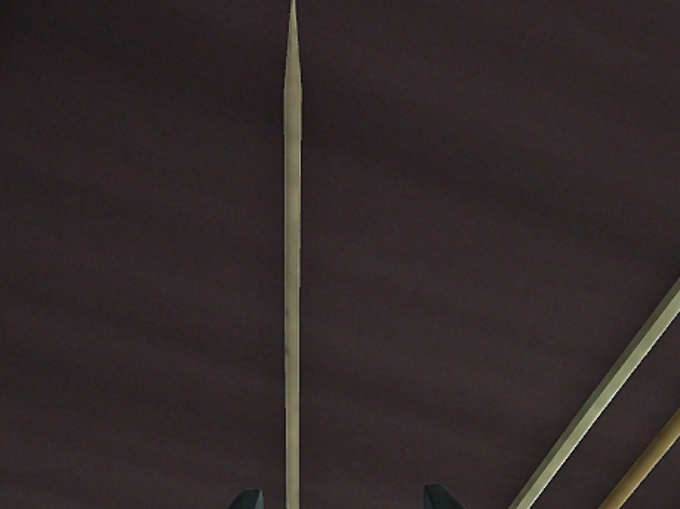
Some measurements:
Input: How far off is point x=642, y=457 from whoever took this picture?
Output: 17.1 cm.
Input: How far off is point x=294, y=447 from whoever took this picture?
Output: 16.4 cm.
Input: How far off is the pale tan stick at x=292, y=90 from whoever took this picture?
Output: 12.1 cm.
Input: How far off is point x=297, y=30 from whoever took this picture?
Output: 11.8 cm.
